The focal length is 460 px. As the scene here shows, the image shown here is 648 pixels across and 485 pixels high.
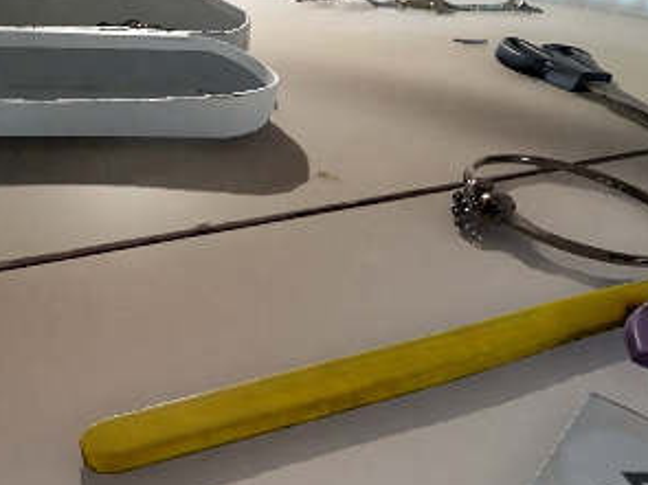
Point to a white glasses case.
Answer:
[91, 84]

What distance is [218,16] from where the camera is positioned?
26.5cm

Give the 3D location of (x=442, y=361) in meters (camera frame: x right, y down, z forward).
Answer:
(0.022, 0.026, 0.100)

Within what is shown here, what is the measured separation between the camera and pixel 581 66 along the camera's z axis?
1.010 feet

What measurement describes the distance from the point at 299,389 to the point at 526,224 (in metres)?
0.094

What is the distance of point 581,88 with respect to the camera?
303mm

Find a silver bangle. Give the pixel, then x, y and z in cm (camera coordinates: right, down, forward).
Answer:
(477,205), at (3.9, -0.7, 15.7)

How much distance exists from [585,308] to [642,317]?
11 millimetres

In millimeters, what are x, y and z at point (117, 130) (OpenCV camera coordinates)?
(-77, -39, 166)

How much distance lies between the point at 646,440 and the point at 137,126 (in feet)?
0.538

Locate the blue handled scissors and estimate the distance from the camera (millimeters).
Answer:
(578, 62), 319 millimeters

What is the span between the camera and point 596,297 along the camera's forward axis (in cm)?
13.2

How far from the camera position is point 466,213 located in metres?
0.156

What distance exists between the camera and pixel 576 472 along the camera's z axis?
0.279 ft

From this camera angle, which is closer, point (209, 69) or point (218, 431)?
point (218, 431)

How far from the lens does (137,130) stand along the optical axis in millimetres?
168

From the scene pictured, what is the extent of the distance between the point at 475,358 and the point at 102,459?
0.251 ft

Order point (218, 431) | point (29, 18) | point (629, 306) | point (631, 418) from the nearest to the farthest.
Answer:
point (218, 431)
point (631, 418)
point (629, 306)
point (29, 18)

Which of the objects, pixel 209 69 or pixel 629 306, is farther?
pixel 209 69

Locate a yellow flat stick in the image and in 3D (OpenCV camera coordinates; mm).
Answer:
[176,433], at (-25, 32, 69)

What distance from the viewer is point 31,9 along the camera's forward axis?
0.776ft
